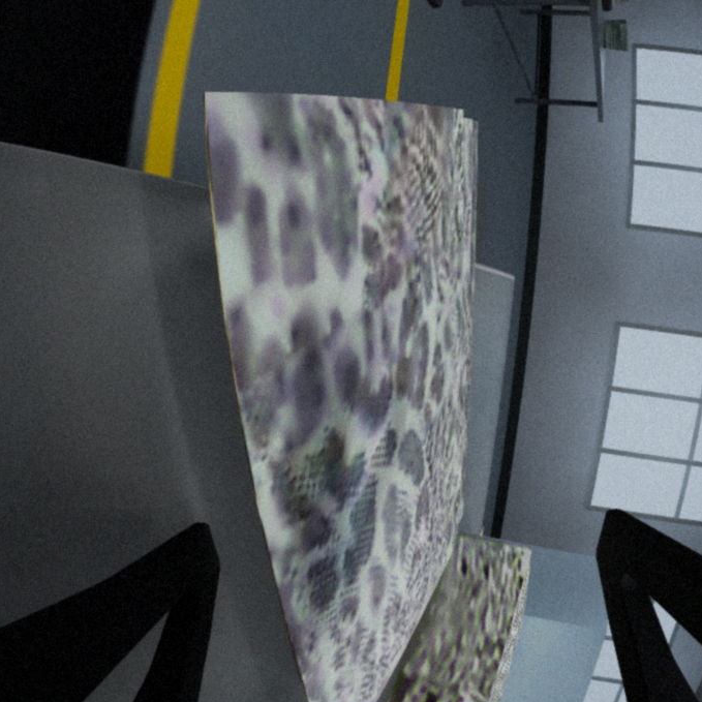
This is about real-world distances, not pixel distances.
How much is the distance from the point at (291,628) to the point at (336,485)?

Straight line: 3.5 centimeters.

What is the depth value of the point at (398,614)?

Roughly 17.9 centimeters from the viewpoint.

The point at (276,548) and the point at (336,485): which is further from the camera?

Farther: the point at (336,485)

Could you estimate how far the point at (291,628) is from the camera?

Close to 10.9 centimeters.

From the camera, how far is the point at (357,177)?

The point at (357,177) sits about 10.9 centimeters away.

